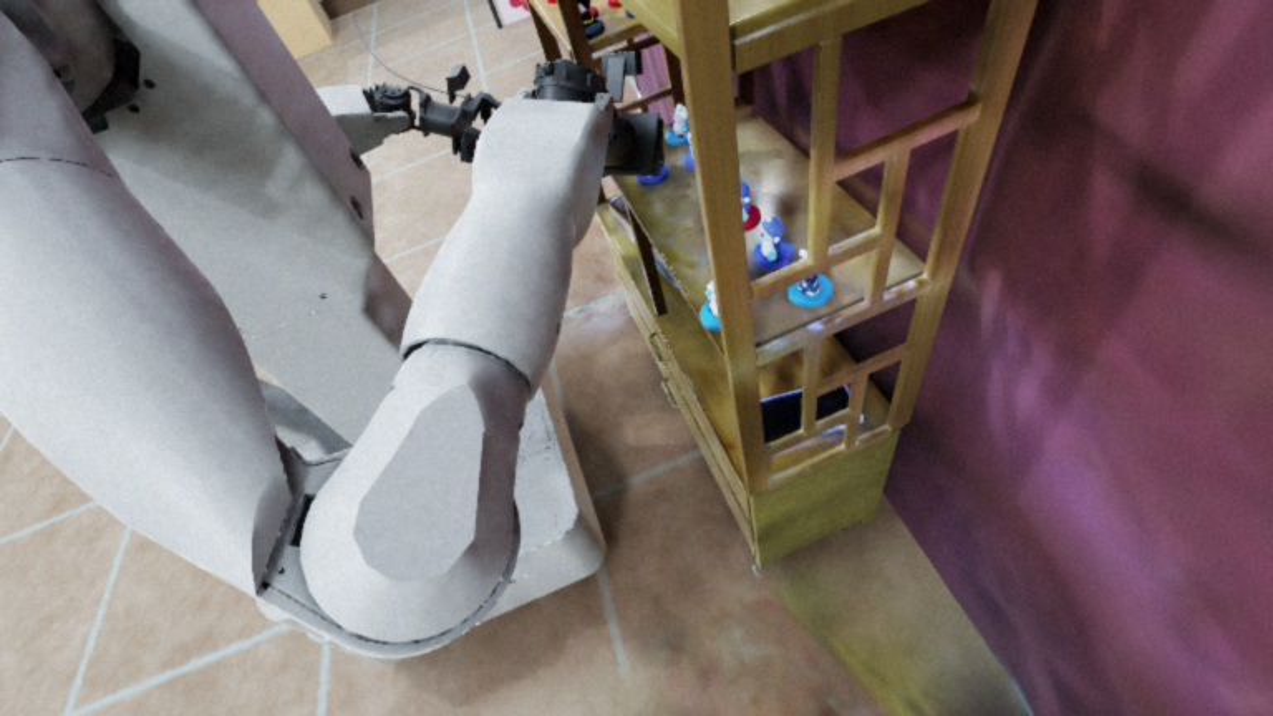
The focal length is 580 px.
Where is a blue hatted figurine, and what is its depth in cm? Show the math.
Pixel: (773, 231)
Edge pixels: (773, 217), (773, 268)
Apparent span = 268 - 217 = 51 px
Real span ≈ 5.5 cm
Distance = focal length · real span / apparent span = 580 · 5.5 / 51 = 62.5 cm
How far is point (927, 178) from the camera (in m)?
0.614
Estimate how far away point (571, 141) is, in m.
0.468
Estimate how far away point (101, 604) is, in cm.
138.7
